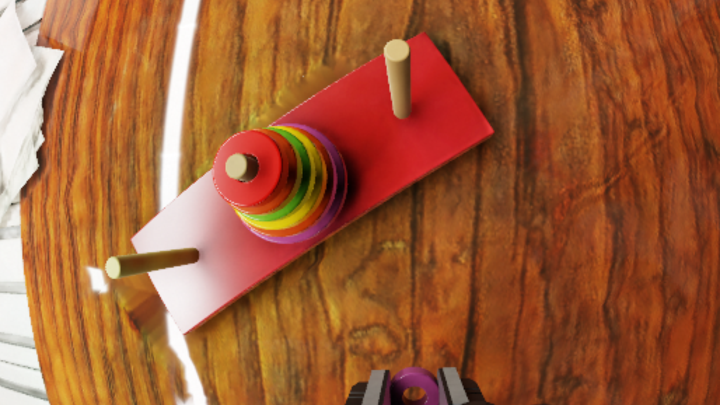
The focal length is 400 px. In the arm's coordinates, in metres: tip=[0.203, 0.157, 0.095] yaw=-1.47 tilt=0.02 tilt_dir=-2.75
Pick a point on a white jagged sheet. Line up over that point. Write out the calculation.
White jagged sheet: at (16, 182)
Spot straight below the gripper: (412, 361)
Error right in the picture ≈ -0.265 m
Error up in the picture ≈ 0.112 m
Picture right, in the arm's axes = (cos(yaw), sin(yaw)) = (cos(-1.47), sin(-1.47)) = (0.101, -0.995)
Picture up, in the arm's axes = (-sin(yaw), cos(yaw)) = (0.995, 0.101)
Move = error right × picture right + error up × picture up = -0.265 × (0.101, -0.995) + 0.112 × (0.995, 0.101) = (0.085, 0.275) m
Goal = tip + move = (0.203, 0.157) + (0.085, 0.275) = (0.288, 0.432) m
Length of the move = √(0.085² + 0.275²) = 0.288 m
Lined up before moving (within 0.02 m)? 0.288 ≥ 0.02, so no
